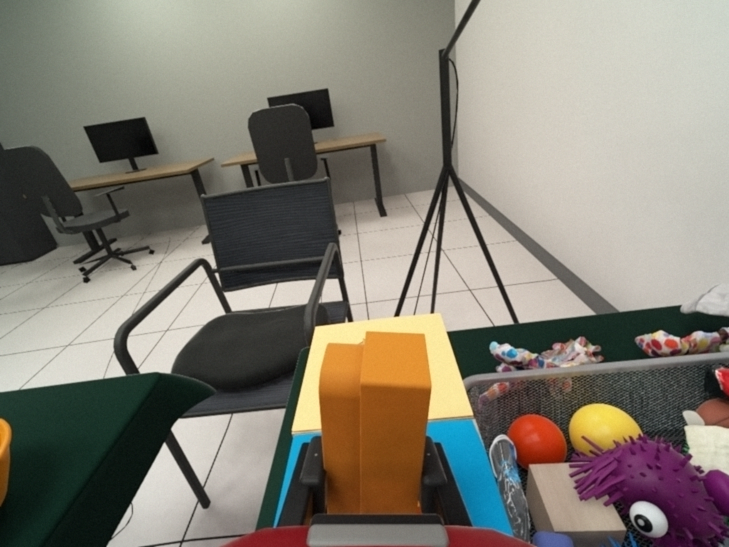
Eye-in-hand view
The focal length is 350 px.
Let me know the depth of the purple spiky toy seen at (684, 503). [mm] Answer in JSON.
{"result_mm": 249}
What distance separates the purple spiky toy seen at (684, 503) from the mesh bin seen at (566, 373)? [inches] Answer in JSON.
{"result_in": 5.0}
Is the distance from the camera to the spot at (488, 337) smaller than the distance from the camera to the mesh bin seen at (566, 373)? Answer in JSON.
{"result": false}
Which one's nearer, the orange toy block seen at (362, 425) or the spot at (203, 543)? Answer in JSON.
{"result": "orange toy block seen at (362, 425)"}
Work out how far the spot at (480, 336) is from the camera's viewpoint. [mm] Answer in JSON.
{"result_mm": 549}
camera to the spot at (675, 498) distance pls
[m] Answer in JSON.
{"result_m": 0.250}
